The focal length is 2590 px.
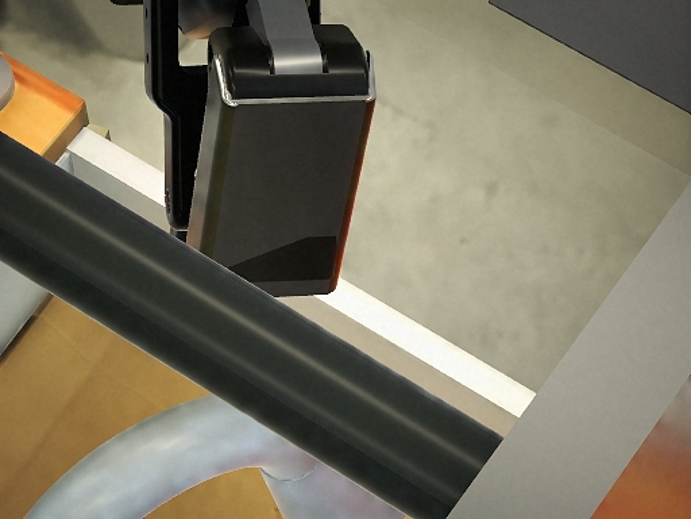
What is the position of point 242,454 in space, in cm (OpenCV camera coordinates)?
(-2.6, 4.8, 64.0)

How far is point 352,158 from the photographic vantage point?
0.492 m

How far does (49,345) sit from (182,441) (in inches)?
14.18

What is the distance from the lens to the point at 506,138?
1.587m

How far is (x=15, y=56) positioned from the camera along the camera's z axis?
161.8cm

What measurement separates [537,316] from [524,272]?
3.1 centimetres

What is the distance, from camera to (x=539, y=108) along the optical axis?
1597mm

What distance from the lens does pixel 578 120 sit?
5.225 feet

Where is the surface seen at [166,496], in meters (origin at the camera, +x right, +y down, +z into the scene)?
(-0.044, 0.058, 0.631)

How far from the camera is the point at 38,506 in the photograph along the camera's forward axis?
633mm

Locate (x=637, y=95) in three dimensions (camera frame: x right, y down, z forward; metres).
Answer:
(0.181, -0.102, 1.601)

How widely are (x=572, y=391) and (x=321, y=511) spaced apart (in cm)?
43.3

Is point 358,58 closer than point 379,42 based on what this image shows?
Yes

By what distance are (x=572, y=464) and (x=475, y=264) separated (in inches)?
50.76

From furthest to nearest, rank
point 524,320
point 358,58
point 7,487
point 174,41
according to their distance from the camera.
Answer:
point 524,320, point 7,487, point 174,41, point 358,58

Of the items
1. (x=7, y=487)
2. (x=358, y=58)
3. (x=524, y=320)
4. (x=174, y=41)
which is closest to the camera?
(x=358, y=58)

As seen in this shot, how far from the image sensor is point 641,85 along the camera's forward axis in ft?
5.256

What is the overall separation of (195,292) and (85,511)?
0.302 metres

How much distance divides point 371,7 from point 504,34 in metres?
0.086

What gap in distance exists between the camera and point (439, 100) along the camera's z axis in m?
1.600

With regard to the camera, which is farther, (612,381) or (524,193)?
(524,193)

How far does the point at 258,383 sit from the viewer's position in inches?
12.92

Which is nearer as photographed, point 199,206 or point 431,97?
point 199,206
